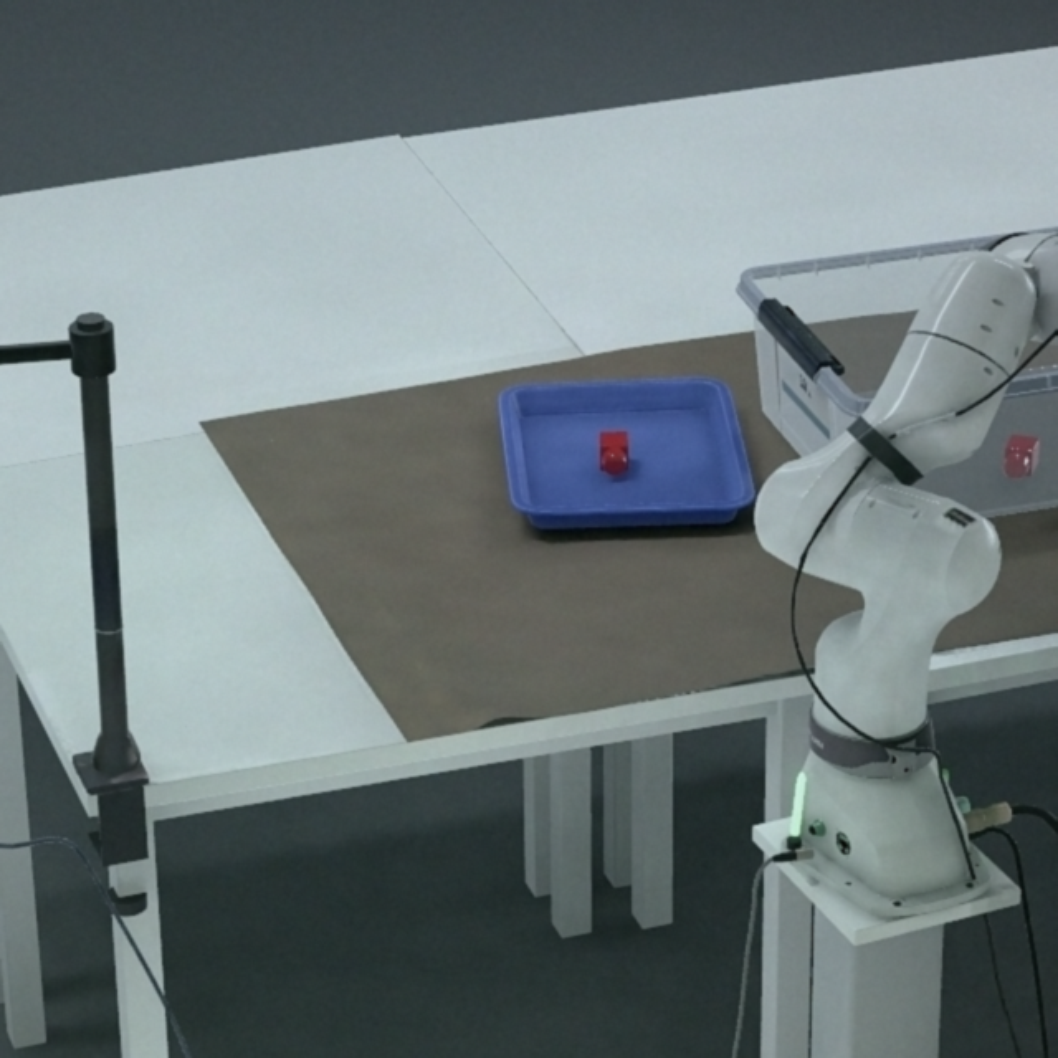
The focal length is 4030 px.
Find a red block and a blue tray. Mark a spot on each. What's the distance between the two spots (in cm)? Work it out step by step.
Red block: at (612, 450), depth ≈ 447.2 cm
Blue tray: at (559, 460), depth ≈ 452.2 cm
Gap across the image ≈ 5.9 cm
Depth gap = 452.2 − 447.2 = 5.0 cm
Total distance = √(gap across the image² + depth gap²) = √(5.9² + 5.0²) = 7.7 cm
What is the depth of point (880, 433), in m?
3.85
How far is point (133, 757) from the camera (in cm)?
391.4
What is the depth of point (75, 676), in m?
4.11
